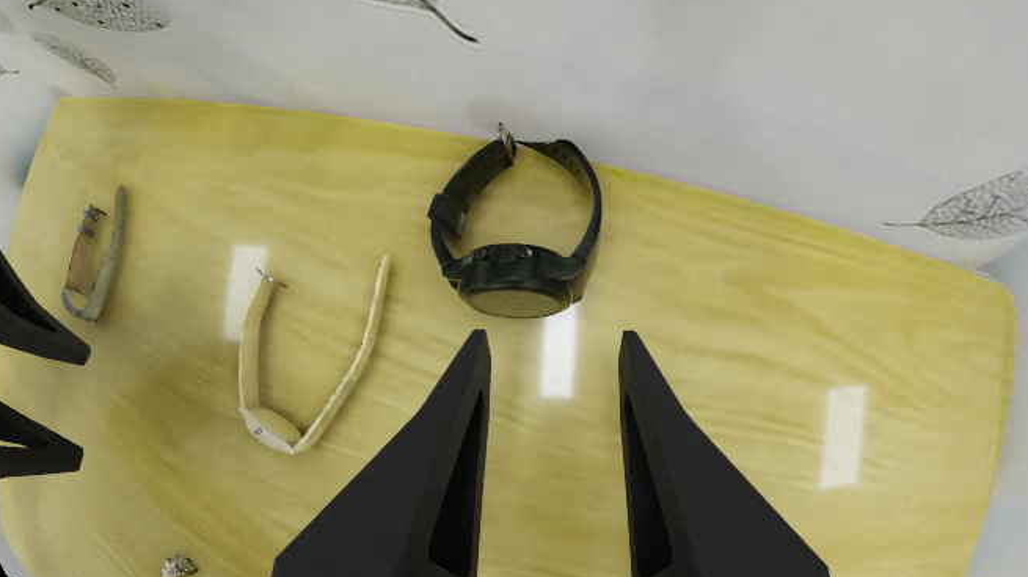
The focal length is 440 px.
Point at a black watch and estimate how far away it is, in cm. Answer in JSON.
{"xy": [506, 283], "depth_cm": 15.9}
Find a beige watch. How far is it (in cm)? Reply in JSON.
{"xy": [262, 420], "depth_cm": 16.9}
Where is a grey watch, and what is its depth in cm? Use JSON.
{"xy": [82, 306], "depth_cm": 18.7}
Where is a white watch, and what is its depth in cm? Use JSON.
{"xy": [173, 571], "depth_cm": 15.7}
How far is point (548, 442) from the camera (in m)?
0.194
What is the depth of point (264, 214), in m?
0.218
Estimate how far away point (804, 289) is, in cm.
20.8
